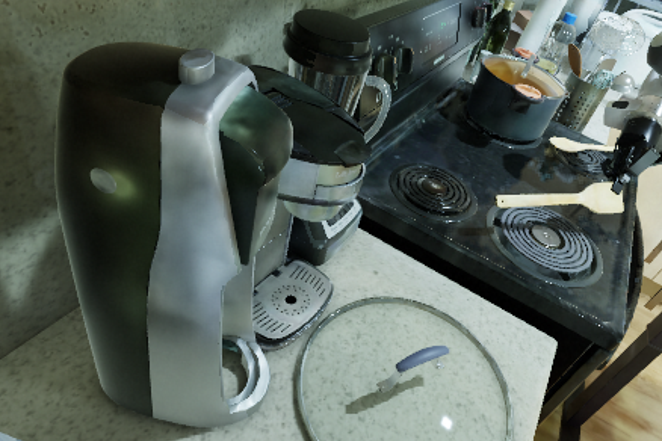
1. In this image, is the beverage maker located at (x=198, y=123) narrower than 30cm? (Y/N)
Y.
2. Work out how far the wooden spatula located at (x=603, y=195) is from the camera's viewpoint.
Approx. 94.2cm.
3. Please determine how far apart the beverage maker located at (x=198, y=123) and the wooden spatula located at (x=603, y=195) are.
Approx. 84.9cm.
